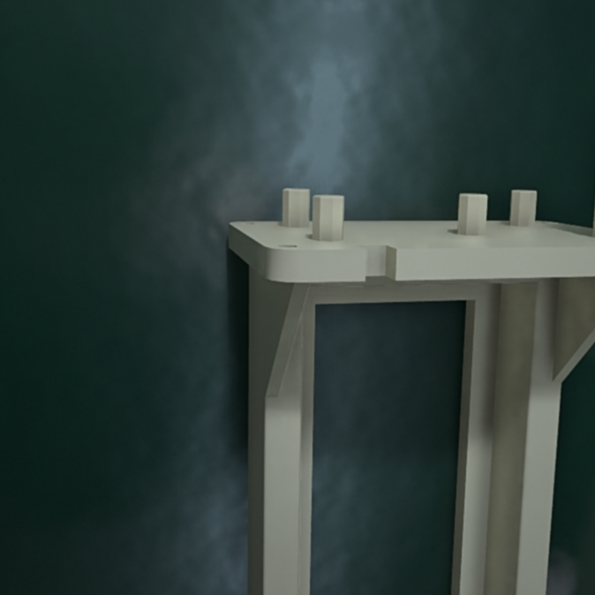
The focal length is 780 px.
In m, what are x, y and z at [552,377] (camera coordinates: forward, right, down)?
(0.134, 0.044, 0.014)

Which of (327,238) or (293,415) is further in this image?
(293,415)

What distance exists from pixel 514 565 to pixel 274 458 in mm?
51

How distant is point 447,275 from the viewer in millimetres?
99

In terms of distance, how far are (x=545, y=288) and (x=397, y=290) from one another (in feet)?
0.082

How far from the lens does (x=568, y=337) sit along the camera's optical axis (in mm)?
129

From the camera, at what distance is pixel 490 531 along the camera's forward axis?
15.0 cm

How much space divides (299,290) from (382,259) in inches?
0.45

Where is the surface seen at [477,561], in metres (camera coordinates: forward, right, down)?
(0.152, 0.035, 0.051)

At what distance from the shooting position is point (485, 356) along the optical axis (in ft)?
0.473

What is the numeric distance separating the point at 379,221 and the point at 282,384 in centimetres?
3.6

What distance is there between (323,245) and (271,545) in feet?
0.181

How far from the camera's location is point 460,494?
0.494 ft

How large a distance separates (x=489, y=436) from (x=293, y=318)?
0.196 ft

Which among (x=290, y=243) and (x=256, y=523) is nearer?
(x=290, y=243)

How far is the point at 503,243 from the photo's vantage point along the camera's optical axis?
0.106 meters

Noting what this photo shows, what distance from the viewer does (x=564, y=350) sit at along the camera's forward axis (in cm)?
13.0

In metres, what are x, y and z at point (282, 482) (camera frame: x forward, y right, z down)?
(0.126, -0.002, 0.030)

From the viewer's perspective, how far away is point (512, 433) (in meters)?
0.140

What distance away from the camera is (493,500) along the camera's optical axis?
0.485 feet

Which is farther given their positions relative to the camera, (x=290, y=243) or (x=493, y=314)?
(x=493, y=314)
